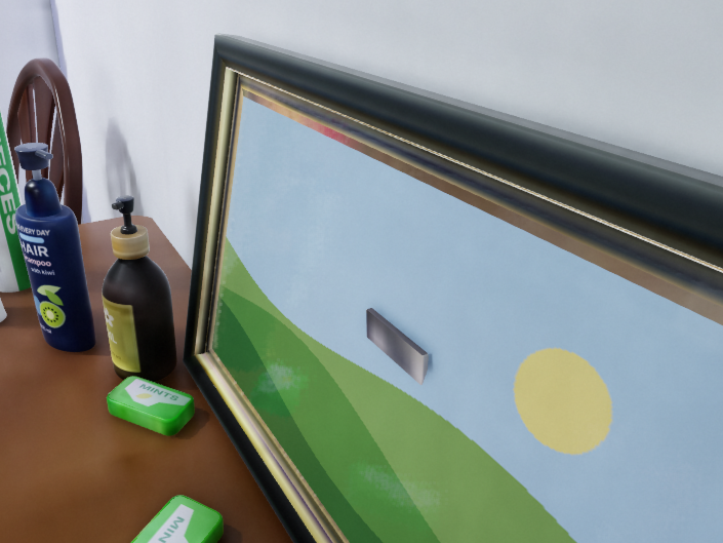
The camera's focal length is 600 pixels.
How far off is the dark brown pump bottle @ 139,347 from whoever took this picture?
The range from the camera to the dark brown pump bottle @ 139,347 is 614 mm.

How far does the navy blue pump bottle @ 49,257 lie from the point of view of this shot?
Along the camera's viewing axis, the navy blue pump bottle @ 49,257 is 618 mm out.

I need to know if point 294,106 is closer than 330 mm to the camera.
no

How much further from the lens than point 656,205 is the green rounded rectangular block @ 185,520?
The additional distance from the camera to the green rounded rectangular block @ 185,520, beyond point 656,205, is 217 mm.

